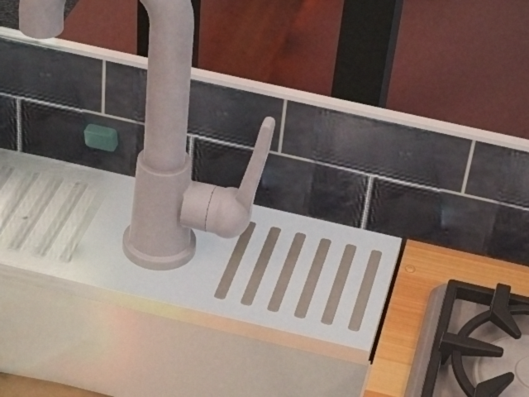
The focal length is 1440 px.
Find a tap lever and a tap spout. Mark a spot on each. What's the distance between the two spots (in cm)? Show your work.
Tap lever: at (228, 213), depth ≈ 91.6 cm
Tap spout: at (159, 150), depth ≈ 90.0 cm
Difference across the image ≈ 5.8 cm
Depth difference = 91.6 − 90.0 = 1.6 cm
Total distance = √(difference across the image² + depth difference²) = √(5.8² + 1.6²) = 6.0 cm
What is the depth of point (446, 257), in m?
0.98
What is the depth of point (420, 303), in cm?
94.2
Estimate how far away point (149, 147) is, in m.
0.90
